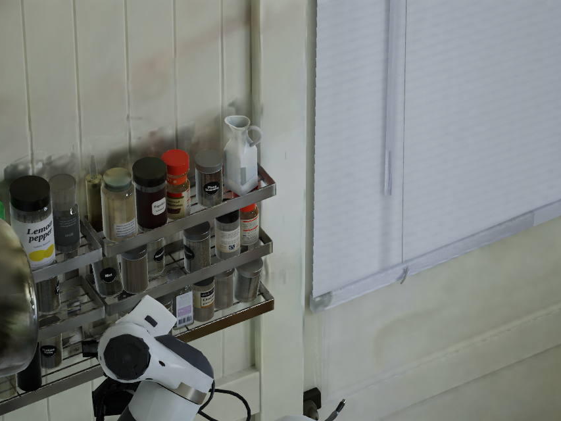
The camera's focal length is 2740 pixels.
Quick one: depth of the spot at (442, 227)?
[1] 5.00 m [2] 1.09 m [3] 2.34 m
[1] 5.00 m
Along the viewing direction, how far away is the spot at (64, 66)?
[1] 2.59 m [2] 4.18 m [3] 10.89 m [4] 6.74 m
[2] 4.18 m
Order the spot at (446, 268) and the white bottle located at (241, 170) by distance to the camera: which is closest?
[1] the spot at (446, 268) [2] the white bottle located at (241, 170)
[2] the white bottle located at (241, 170)
